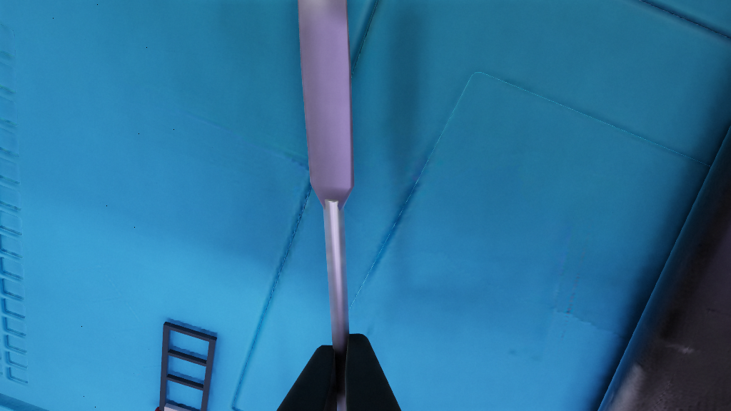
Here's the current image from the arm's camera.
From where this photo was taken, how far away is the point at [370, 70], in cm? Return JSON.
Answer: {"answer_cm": 10.1}
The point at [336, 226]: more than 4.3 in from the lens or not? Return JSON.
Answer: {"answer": false}
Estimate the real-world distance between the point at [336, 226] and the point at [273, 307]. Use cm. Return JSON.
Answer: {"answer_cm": 5.9}
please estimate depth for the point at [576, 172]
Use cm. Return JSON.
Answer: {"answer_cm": 10.5}
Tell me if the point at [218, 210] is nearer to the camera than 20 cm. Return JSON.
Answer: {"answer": true}
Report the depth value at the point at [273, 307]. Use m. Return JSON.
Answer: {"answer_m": 0.139}
